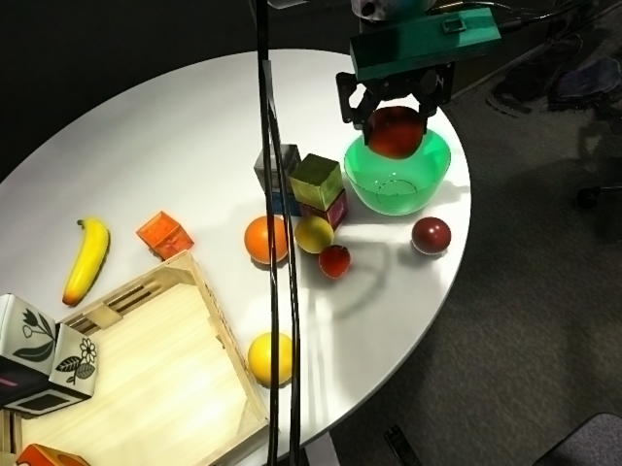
depth difference (the surface at <198, 37> farther than the light green cube @ <318, 183>) (inches) = 24.7
the red apple @ <393, 134> depth (from camera) (inches) = 19.7
the surface at <550, 159> depth (inches) = 61.5
depth reading for the small red fruit @ <328, 256> (inches) = 20.4
range the light green cube @ <318, 183> to the surface at <73, 412> (inches) = 17.3
distance camera to the yellow toy lemon @ <309, 229> (inches) = 21.3
